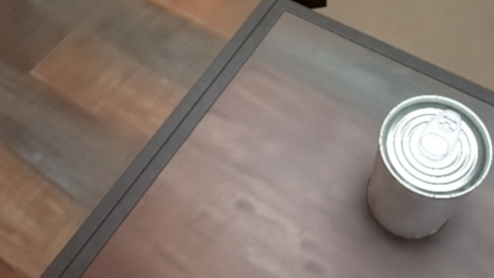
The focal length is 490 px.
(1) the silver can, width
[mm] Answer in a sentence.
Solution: The estimated width of the silver can is 52 millimetres.
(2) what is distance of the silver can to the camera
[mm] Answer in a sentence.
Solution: Seen from the camera, the silver can lies at a depth of 236 millimetres.
